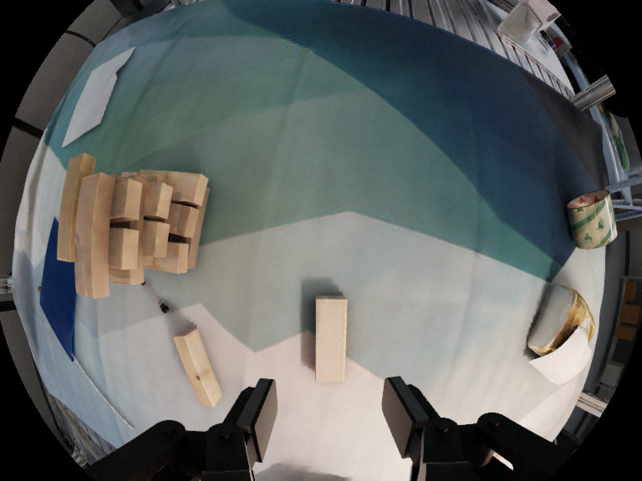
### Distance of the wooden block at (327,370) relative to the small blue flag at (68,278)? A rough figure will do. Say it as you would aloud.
Thirty-seven centimetres

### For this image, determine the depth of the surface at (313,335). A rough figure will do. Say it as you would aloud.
Nineteen centimetres

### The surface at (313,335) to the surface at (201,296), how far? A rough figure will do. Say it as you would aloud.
Eleven centimetres

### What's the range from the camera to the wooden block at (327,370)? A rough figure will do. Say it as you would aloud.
Seventeen centimetres

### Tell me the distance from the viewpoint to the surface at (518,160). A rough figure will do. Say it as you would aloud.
Twenty centimetres

